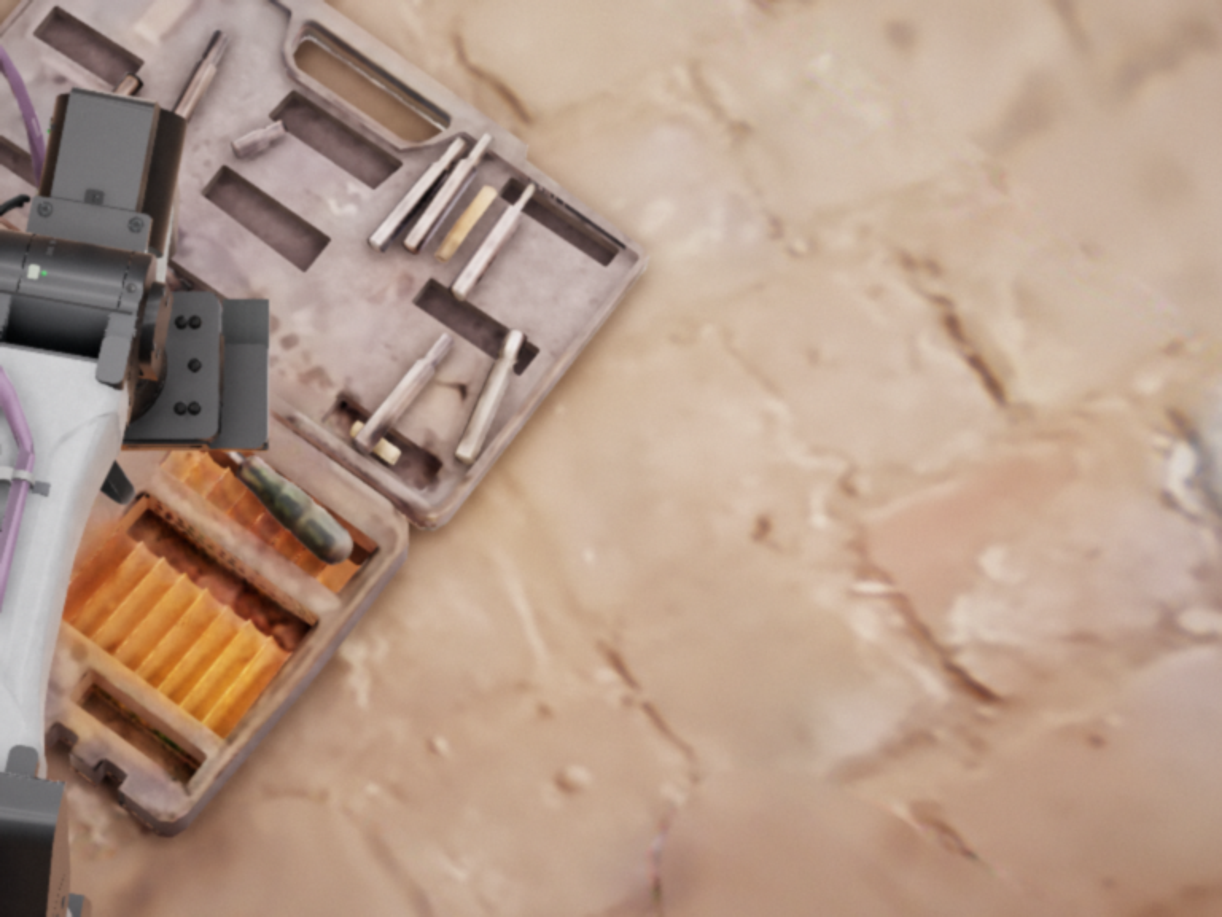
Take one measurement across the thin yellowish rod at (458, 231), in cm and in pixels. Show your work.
Actual span ≈ 4.7 cm
Edge pixels: (438, 260), (491, 187)
Apparent span = √((491 - 438)² + (260 - 187)²) = 90 px
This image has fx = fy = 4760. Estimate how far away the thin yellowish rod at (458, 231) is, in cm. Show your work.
Distance = focal length · actual span / apparent span = 4760 · 4.7 / 90 = 248.6 cm
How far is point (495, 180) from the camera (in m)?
2.424
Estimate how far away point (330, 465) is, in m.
2.350
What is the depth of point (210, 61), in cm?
242.7
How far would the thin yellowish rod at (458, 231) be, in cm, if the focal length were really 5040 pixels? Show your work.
Distance = focal length · actual span / apparent span = 5040 · 4.7 / 90 = 263.2 cm
